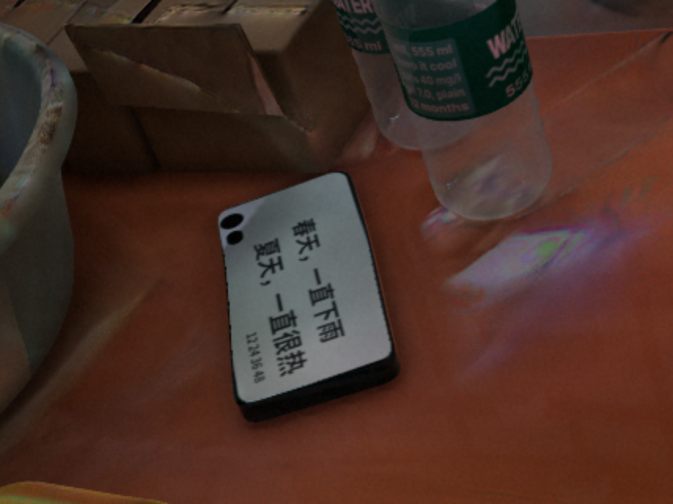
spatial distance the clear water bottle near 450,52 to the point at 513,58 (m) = 0.032
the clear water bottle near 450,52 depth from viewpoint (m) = 0.601
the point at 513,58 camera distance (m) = 0.615
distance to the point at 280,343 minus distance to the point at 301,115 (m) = -0.097
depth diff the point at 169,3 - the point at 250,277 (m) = 0.109
